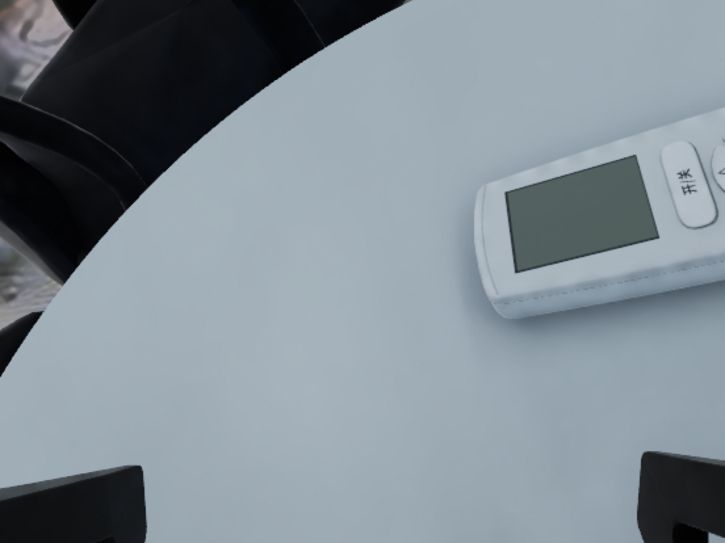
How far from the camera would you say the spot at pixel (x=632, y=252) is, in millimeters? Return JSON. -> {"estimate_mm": 195}
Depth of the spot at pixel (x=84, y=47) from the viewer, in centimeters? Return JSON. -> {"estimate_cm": 97.2}
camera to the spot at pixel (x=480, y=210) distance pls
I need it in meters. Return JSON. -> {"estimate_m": 0.228}
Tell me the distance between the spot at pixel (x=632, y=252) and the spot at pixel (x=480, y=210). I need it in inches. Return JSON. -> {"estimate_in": 2.0}
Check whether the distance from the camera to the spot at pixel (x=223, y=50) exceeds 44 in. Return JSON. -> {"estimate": false}
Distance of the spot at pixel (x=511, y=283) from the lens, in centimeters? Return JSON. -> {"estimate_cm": 20.8}
